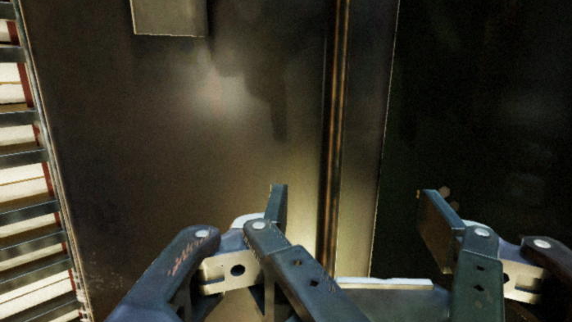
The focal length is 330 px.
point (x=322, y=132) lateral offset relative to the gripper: left by 1.4 centimeters
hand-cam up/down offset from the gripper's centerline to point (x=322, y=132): up by 2.8 centimeters
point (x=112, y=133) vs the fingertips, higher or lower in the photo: higher
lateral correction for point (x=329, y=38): left
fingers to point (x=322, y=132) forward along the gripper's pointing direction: 3.0 centimeters
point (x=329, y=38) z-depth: 17.3 centimeters
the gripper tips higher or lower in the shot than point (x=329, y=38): lower
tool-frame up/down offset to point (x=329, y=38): up by 8.0 centimeters
